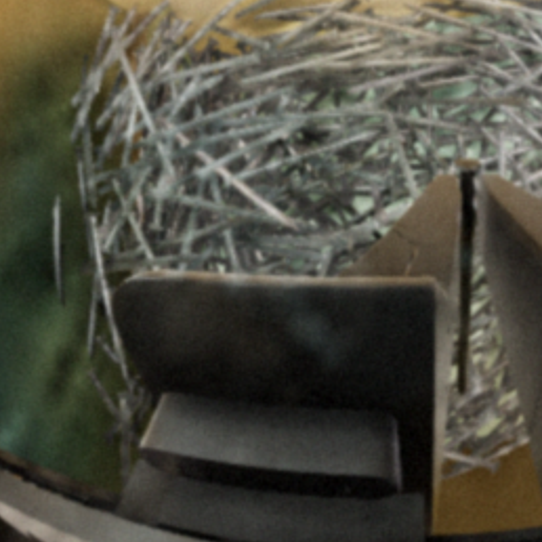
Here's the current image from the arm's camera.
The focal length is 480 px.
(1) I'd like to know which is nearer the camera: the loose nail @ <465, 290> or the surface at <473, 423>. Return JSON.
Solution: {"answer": "loose nail @ <465, 290>"}
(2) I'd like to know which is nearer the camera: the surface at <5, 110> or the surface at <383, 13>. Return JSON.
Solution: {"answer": "surface at <5, 110>"}
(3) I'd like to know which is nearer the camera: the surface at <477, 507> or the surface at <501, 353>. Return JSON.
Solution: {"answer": "surface at <477, 507>"}
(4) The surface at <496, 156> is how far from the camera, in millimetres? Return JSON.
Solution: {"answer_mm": 185}
